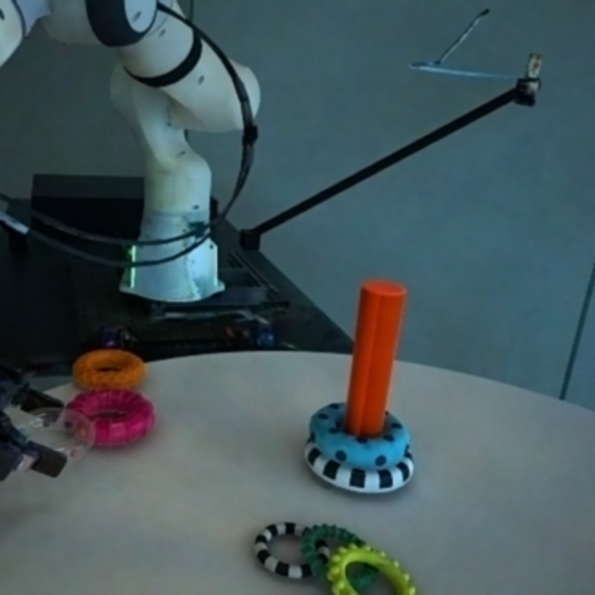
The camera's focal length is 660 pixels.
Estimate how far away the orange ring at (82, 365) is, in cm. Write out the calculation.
Physical size ~ 8.7 cm
Edges: (72, 369), (145, 369)
Apparent size = 145 - 72 = 73 px
Depth = focal length * physical size / apparent size = 660 * 8.7 / 73 = 78.7 cm
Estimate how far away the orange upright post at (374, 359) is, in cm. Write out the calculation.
Physical size ~ 3.8 cm
Edges: (352, 356), (394, 362)
Apparent size = sqrt((394 - 352)**2 + (362 - 356)**2) = 42 px
Depth = focal length * physical size / apparent size = 660 * 3.8 / 42 = 59.7 cm
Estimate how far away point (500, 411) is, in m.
0.802
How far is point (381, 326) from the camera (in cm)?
59.8
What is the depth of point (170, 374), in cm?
84.5
